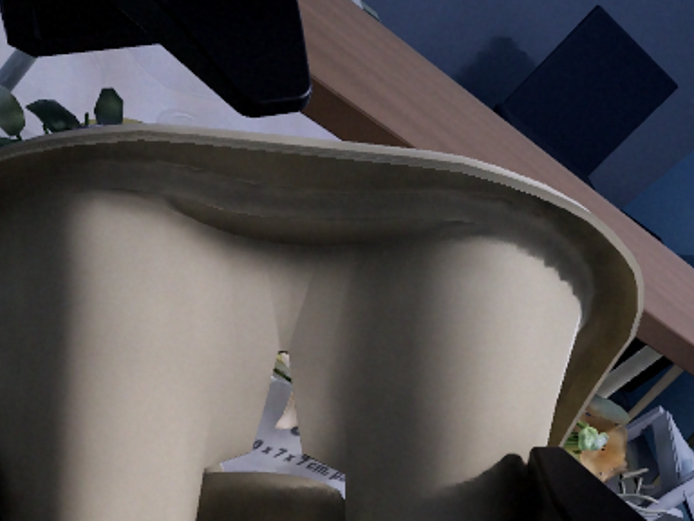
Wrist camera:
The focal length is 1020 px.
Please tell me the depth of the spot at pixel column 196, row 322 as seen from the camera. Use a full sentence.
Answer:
The estimated depth of the spot at pixel column 196, row 322 from the camera is 0.130 m.
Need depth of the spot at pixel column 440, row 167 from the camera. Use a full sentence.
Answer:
The spot at pixel column 440, row 167 appears at a camera distance of 0.127 m.
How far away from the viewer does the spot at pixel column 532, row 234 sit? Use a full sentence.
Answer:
Along the camera's viewing axis, the spot at pixel column 532, row 234 is 0.138 m out.
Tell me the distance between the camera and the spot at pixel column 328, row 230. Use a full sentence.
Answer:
The spot at pixel column 328, row 230 has a depth from the camera of 0.136 m.
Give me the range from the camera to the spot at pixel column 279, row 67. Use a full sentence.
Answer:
The distance from the camera to the spot at pixel column 279, row 67 comes out to 0.154 m.
